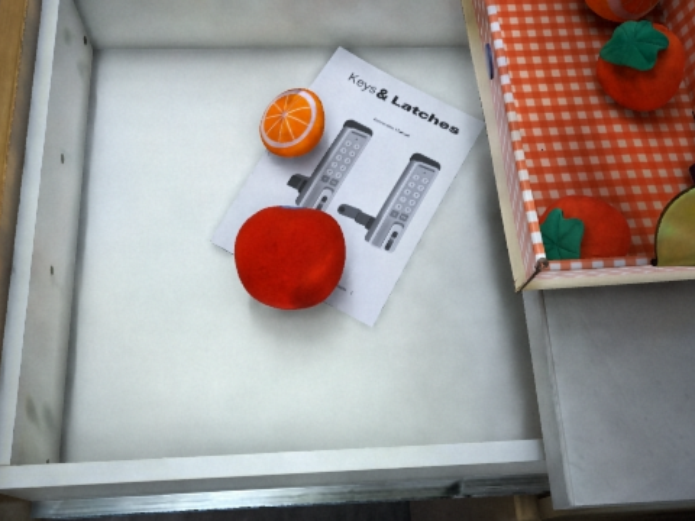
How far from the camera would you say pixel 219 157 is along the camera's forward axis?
0.64 m

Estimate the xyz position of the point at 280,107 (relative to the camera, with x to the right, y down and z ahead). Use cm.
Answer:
(-5.4, -12.2, 61.5)

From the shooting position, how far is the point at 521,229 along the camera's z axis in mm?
370

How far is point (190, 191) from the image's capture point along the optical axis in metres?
0.63

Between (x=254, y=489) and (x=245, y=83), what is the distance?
34.3 cm

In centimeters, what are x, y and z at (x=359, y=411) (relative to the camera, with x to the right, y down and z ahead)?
(0.9, 11.2, 57.1)

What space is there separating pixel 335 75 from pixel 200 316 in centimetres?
24.0

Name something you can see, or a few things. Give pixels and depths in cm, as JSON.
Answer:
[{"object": "orange half plush toy", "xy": [297, 128], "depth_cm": 60.4}, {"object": "red plush", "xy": [643, 73], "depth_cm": 45.4}]

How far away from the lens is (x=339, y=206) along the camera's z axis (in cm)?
63.0

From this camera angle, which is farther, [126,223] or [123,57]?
[123,57]

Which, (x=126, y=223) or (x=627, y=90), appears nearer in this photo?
(x=627, y=90)

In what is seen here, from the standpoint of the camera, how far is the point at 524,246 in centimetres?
36.9

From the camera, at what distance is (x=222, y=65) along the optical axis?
677mm

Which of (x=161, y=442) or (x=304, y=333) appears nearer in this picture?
(x=161, y=442)

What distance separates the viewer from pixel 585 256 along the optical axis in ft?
1.31

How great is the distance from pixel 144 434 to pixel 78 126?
25.3cm

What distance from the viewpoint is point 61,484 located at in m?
0.45

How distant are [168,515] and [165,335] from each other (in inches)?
28.82
